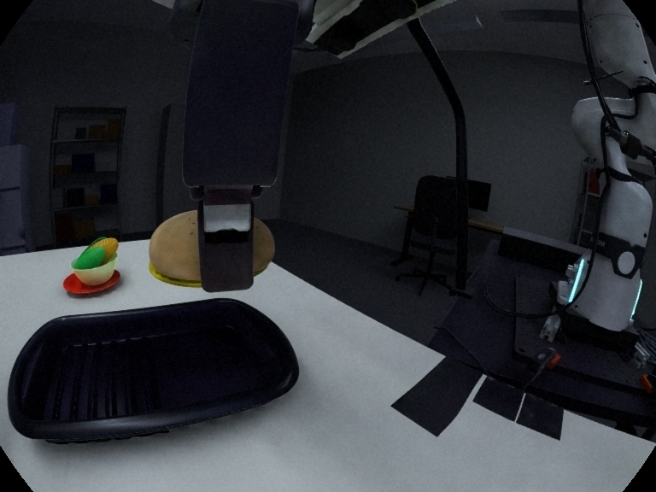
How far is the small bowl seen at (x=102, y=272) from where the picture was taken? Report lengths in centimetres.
27
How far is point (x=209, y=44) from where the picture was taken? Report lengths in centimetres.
5
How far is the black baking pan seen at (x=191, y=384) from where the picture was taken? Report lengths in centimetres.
18
